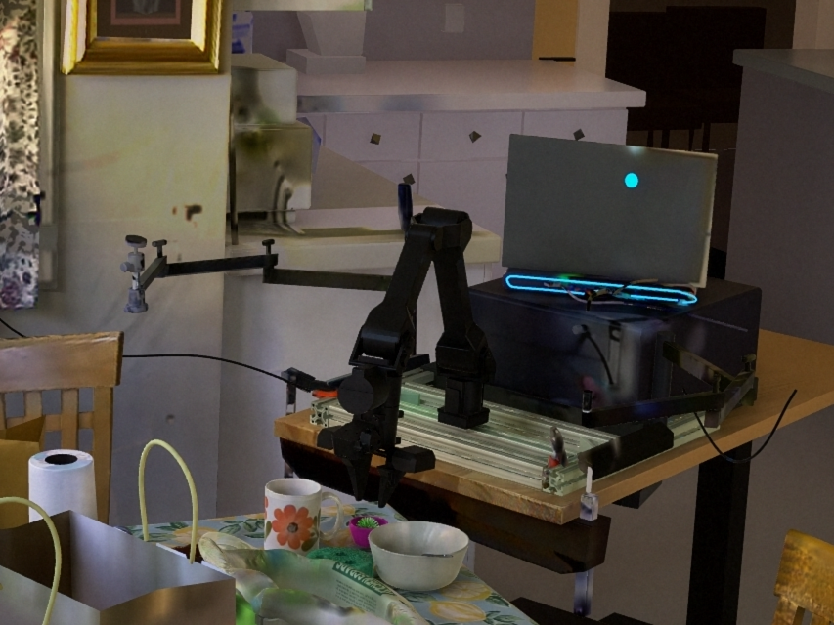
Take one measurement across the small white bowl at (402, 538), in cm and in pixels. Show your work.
Physical size ≈ 13.1 cm
Edges: (372, 556), (464, 556)
Size in the image = 464 − 372 = 92 px
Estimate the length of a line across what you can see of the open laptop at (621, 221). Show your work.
Physical size ≈ 35.7 cm
Edges: (504, 211), (710, 229)
Size in the image = √((710 − 504)² + (229 − 211)²) = 207 px
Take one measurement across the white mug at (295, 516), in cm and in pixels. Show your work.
Physical size ≈ 12.0 cm
Edges: (265, 516), (344, 517)
Size in the image = √((344 − 265)² + (517 − 516)²) = 79 px
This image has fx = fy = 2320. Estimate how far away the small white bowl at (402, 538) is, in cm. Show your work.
Depth = focal length × physical size / size in the image = 2320 × 13.1 / 92 = 330.3 cm
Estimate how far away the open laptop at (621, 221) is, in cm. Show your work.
Depth = focal length × physical size / size in the image = 2320 × 35.7 / 207 = 400.1 cm
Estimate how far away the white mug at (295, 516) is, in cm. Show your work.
Depth = focal length × physical size / size in the image = 2320 × 12.0 / 79 = 352.4 cm
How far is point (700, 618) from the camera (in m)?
4.66
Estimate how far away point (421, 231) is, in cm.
350.5
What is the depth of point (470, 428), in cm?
380.4
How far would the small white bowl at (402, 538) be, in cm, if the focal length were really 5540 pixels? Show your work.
Depth = focal length × physical size / size in the image = 5540 × 13.1 / 92 = 788.8 cm
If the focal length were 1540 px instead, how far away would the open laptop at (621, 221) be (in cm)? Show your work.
Depth = focal length × physical size / size in the image = 1540 × 35.7 / 207 = 265.6 cm
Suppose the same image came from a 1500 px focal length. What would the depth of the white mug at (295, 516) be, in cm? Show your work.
Depth = focal length × physical size / size in the image = 1500 × 12.0 / 79 = 227.8 cm
